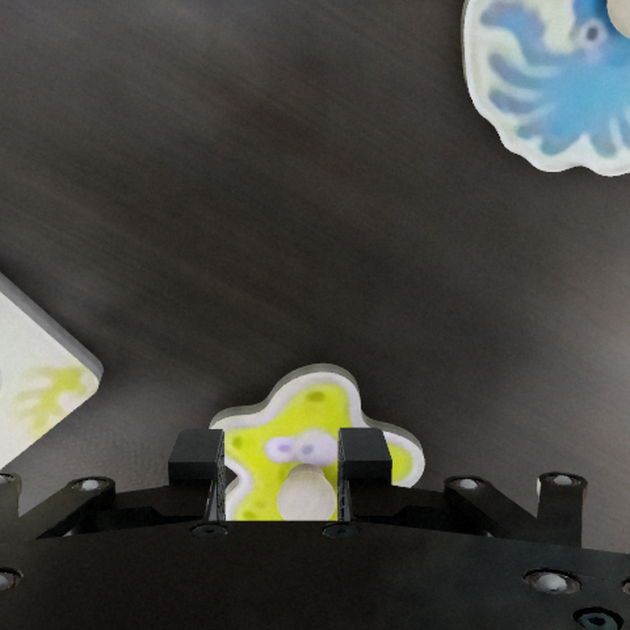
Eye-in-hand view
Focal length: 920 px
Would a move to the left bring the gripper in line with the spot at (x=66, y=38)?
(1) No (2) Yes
(2) Yes
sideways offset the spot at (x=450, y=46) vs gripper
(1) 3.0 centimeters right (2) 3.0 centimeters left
(1) 3.0 centimeters right
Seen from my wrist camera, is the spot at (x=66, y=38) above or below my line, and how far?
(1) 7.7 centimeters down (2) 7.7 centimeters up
(2) 7.7 centimeters up
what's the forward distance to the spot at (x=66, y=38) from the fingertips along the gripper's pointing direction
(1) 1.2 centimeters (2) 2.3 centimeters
(1) 1.2 centimeters
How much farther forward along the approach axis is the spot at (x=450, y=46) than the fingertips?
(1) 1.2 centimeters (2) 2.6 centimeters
(1) 1.2 centimeters
